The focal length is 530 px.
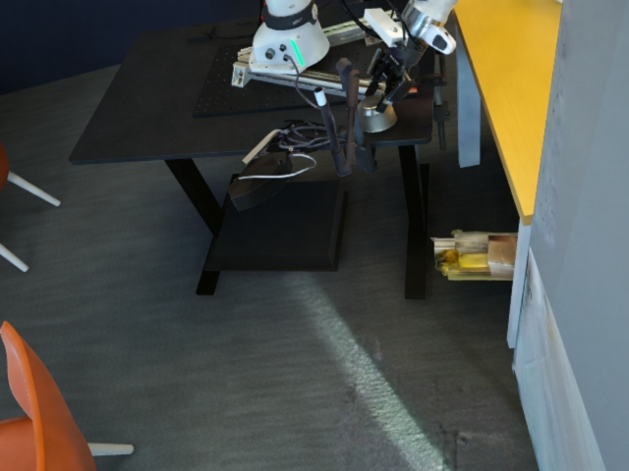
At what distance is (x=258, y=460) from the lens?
1.638m

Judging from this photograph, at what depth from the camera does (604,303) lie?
0.705 metres

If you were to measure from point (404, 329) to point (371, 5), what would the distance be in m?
1.031

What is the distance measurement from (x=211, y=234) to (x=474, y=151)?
3.671 ft

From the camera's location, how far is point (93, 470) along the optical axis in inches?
52.88

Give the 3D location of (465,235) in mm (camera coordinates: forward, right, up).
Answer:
(1566, 447, 1)

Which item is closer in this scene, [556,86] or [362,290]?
[556,86]

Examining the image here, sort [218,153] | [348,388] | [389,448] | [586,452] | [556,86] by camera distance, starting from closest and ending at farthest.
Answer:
[556,86] < [586,452] < [218,153] < [389,448] < [348,388]

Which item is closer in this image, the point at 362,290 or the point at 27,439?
the point at 27,439

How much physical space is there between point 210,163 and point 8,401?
50.44 inches

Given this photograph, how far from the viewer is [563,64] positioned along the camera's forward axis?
2.320 feet

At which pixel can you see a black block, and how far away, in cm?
[245, 191], 122.0 cm

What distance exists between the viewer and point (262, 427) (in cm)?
169.6

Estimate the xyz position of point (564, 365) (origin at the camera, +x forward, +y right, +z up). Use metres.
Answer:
(0.974, 0.461, -0.240)

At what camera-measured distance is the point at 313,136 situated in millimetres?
1300

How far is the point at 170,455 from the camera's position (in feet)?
5.624

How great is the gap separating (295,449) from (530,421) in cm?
69.2

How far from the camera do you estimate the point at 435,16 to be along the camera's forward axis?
1.059 m
